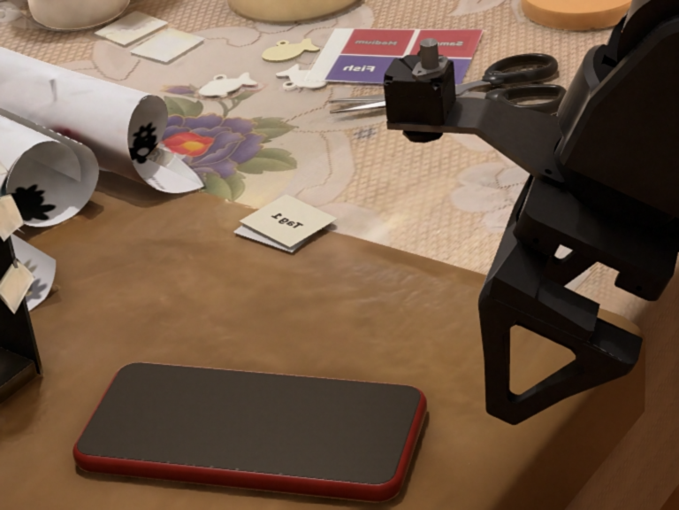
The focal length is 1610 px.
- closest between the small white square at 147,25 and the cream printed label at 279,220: the cream printed label
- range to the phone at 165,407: 31.9 inches
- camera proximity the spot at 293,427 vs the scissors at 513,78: the spot at 293,427
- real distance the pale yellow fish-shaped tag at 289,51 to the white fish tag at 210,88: 2.8 inches
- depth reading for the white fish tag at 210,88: 43.8 inches
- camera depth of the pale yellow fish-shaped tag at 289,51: 45.3 inches
